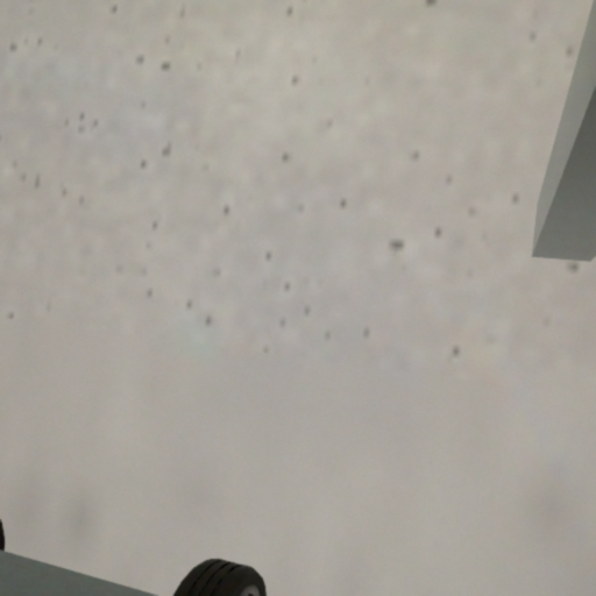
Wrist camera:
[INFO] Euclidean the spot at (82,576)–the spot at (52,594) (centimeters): 3.5
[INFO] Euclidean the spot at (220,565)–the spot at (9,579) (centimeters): 17.8
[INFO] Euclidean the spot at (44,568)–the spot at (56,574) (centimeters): 1.3
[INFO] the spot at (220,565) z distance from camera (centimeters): 57.1
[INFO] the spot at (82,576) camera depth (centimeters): 47.5
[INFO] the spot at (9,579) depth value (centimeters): 45.4
